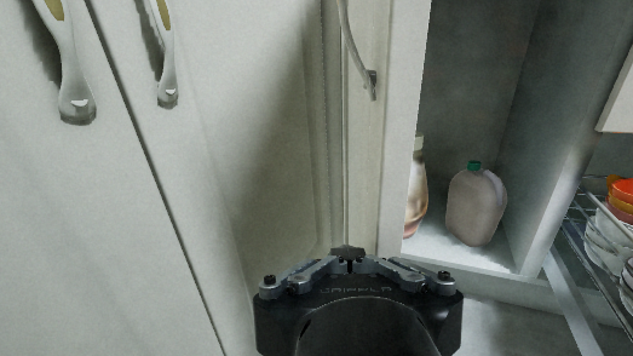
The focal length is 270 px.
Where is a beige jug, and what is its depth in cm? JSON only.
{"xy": [473, 211], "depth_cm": 59.9}
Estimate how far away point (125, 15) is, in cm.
17.9
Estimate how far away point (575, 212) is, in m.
0.769
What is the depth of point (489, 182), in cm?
57.3
